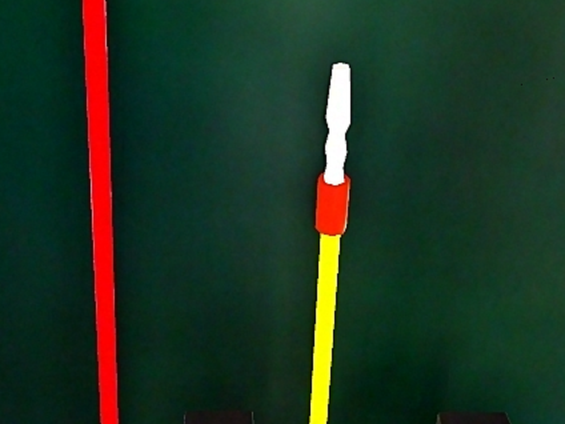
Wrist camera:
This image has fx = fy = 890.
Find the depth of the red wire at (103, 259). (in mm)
Roughly 90 millimetres

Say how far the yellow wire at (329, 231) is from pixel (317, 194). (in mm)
Roughly 4 millimetres

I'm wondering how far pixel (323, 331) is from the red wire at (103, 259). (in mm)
Roughly 25 millimetres

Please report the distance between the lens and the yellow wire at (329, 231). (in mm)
Roughly 89 millimetres

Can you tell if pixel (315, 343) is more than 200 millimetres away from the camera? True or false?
False

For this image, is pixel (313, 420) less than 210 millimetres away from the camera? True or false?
True

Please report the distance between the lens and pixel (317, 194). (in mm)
Roughly 88 millimetres

